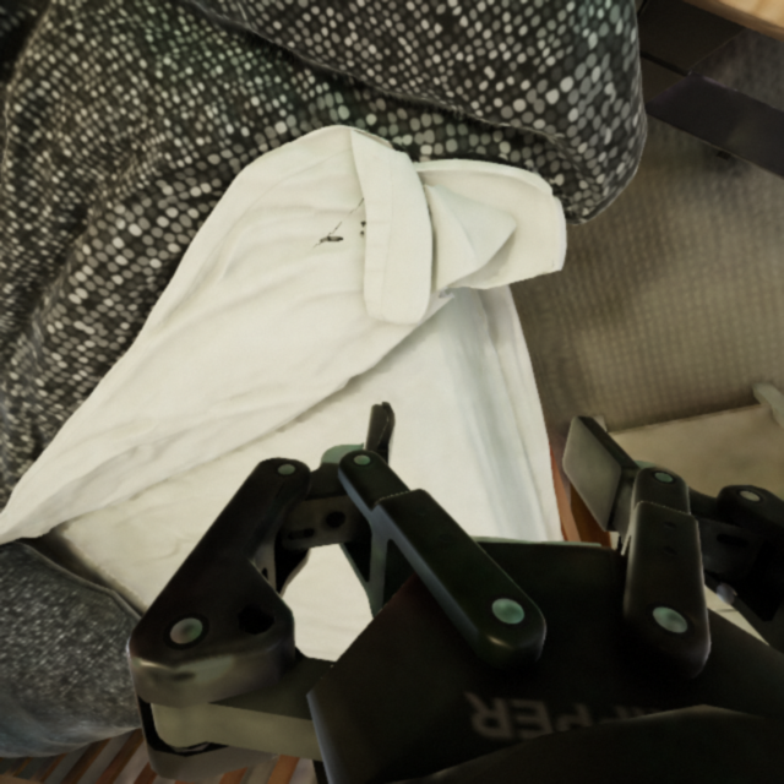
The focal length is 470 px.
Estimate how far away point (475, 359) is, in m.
0.507
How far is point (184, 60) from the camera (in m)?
0.333
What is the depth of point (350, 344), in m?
0.414
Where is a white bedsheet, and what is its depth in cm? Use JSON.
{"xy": [328, 325], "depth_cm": 40.1}
